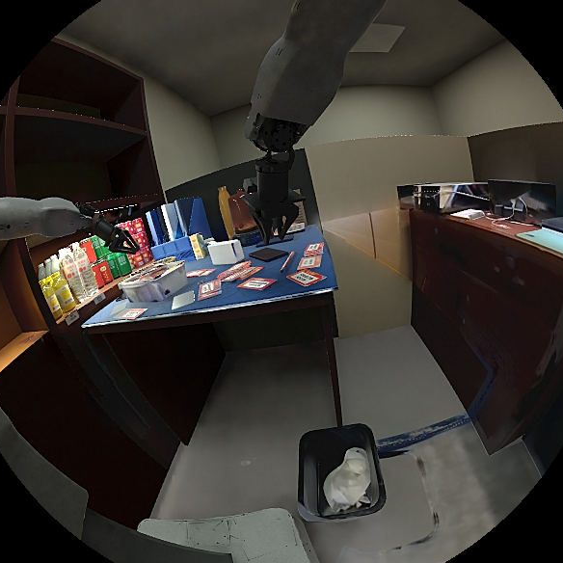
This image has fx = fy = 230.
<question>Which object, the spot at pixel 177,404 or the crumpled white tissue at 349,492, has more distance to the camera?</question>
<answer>the spot at pixel 177,404</answer>
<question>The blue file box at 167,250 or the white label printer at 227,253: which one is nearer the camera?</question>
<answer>the white label printer</answer>
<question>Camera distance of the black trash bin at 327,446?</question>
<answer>approximately 58.2 centimeters</answer>
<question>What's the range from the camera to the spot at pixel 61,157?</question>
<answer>approximately 66.3 centimeters</answer>
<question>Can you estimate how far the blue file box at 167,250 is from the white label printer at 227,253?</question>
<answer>approximately 45.6 centimeters</answer>
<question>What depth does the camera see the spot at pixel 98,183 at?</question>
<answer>approximately 102.2 centimeters</answer>
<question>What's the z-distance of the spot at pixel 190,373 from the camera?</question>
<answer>approximately 108.4 centimeters</answer>
